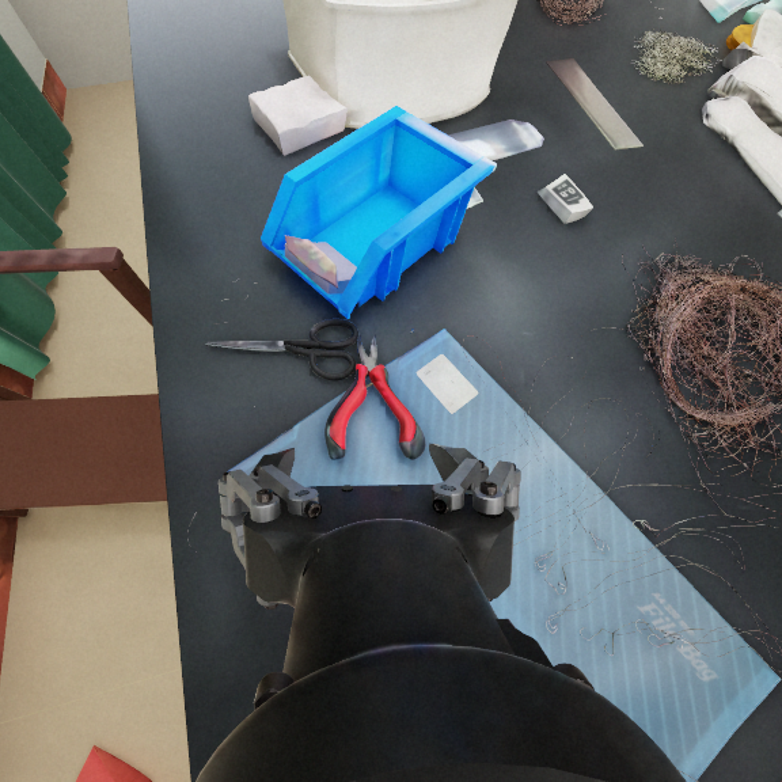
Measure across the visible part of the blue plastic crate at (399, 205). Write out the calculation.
Actual size ≈ 14.0 cm
Edges: (320, 152), (430, 249)
Size in pixels = sqrt((430 - 320)^2 + (249 - 152)^2) = 147 px
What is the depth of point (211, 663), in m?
0.231
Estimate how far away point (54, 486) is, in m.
0.728
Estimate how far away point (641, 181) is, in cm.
40.8
